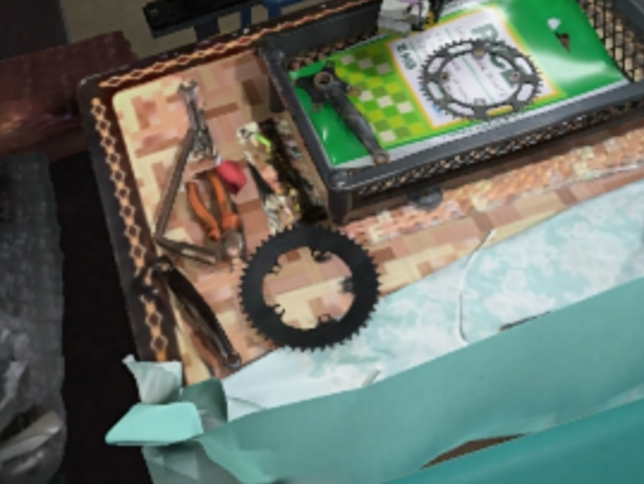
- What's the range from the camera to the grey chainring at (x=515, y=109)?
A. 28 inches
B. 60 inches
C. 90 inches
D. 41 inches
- D
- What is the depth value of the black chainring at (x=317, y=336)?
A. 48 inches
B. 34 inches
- B
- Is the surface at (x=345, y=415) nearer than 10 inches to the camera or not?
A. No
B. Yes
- A
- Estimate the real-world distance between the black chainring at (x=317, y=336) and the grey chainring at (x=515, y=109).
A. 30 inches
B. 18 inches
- B
